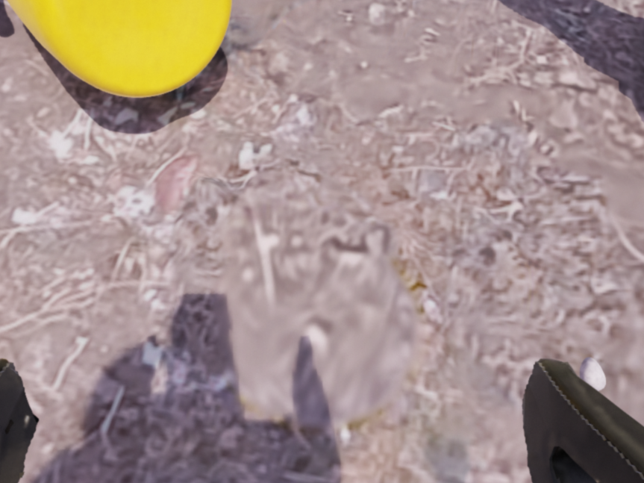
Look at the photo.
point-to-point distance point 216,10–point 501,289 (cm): 25.5
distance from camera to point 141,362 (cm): 32.5
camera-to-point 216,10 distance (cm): 34.5
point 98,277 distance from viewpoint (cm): 35.0
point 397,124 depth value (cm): 41.9
